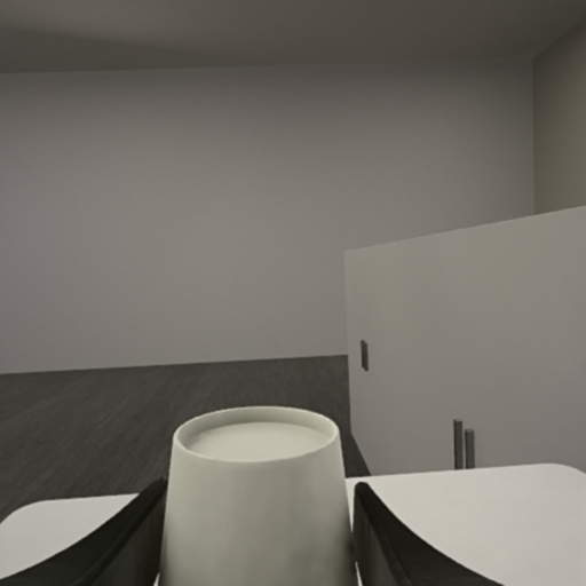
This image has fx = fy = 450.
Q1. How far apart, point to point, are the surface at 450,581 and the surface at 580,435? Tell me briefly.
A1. About 64 cm apart.

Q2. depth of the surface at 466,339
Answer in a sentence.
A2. The depth is 97 cm.

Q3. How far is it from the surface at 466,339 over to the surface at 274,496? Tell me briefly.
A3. 93 cm

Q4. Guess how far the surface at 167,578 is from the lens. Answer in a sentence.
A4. The surface at 167,578 sits about 13 cm away.

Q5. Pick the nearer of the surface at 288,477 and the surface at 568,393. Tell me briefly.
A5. Closer: the surface at 288,477

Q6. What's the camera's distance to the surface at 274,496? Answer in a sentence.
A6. It's roughly 12 cm from the lens.

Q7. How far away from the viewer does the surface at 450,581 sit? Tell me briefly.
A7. Depth: 10 cm.

